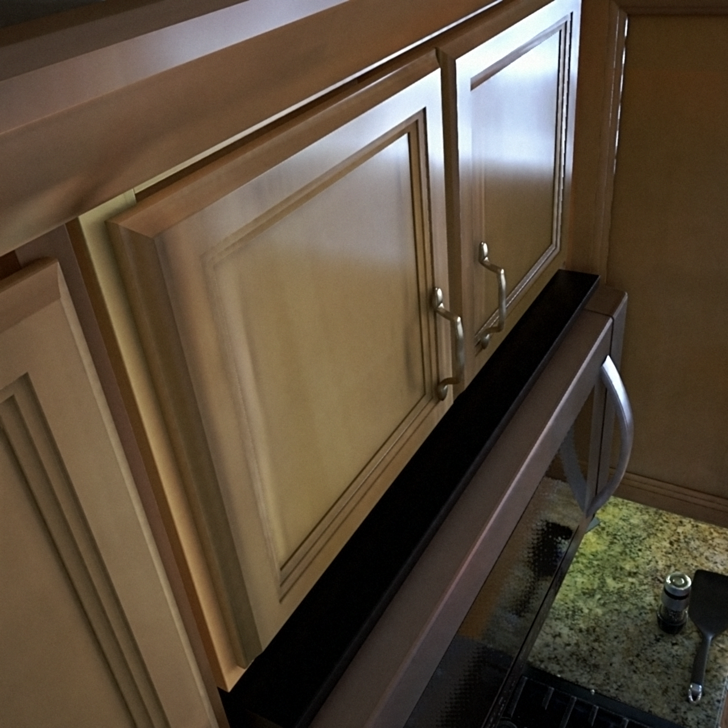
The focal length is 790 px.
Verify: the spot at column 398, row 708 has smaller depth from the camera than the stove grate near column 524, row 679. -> yep
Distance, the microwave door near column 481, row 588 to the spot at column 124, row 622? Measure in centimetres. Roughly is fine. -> 42 centimetres
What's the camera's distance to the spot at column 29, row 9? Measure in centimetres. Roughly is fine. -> 67 centimetres
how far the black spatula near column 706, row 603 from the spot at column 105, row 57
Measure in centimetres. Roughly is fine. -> 178 centimetres
